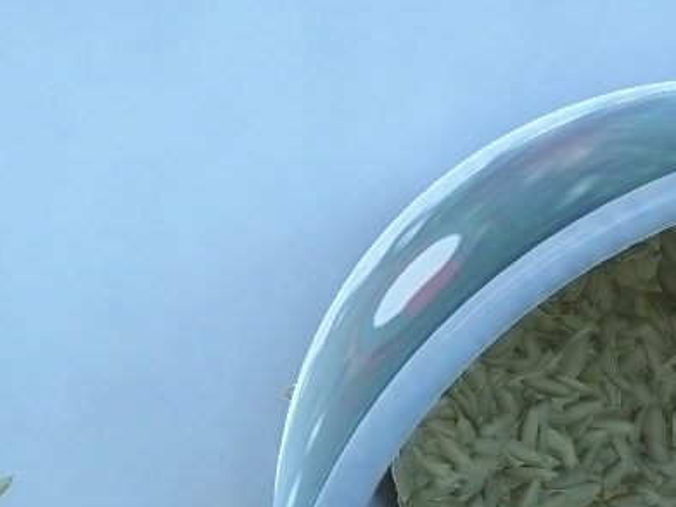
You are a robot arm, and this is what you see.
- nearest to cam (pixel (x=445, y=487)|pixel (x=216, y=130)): pixel (x=445, y=487)
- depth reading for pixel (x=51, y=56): 234 mm
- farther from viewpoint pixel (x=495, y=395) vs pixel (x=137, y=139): pixel (x=137, y=139)
